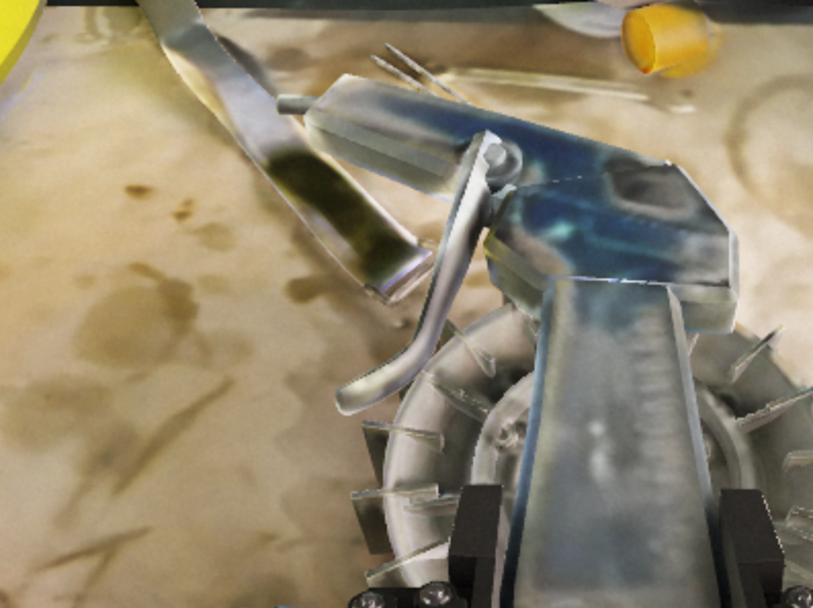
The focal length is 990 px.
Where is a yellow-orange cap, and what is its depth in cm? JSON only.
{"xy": [664, 33], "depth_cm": 42.2}
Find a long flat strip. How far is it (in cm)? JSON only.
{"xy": [351, 218], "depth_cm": 38.1}
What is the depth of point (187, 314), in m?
0.35
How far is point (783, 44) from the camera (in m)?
0.45
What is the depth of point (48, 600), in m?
0.28
